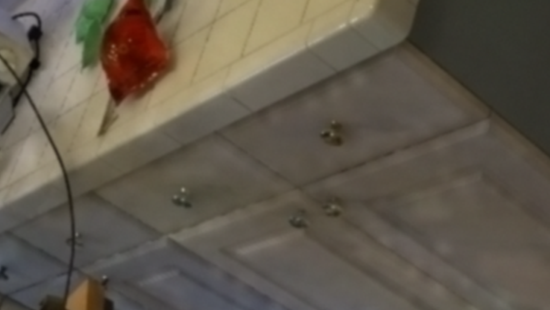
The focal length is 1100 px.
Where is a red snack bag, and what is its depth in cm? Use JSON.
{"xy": [126, 53], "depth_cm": 149.6}
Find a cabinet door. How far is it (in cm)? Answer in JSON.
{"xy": [284, 233], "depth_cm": 165.6}
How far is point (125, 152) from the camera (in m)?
1.53
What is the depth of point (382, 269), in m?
1.67
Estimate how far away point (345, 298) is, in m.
1.80
